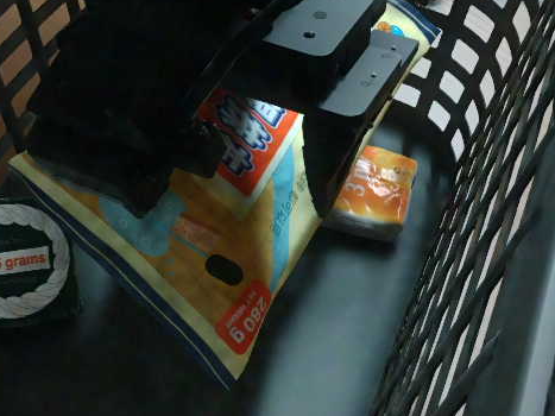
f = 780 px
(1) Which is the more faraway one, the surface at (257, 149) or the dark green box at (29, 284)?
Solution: dark green box at (29, 284)
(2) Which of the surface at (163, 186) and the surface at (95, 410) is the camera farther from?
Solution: surface at (95, 410)
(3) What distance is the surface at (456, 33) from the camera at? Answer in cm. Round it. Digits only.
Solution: 45
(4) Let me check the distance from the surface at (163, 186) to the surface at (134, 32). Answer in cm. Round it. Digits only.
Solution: 5
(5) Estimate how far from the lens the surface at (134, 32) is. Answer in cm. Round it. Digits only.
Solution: 26
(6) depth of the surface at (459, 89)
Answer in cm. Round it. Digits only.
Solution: 58
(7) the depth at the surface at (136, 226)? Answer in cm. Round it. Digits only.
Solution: 31
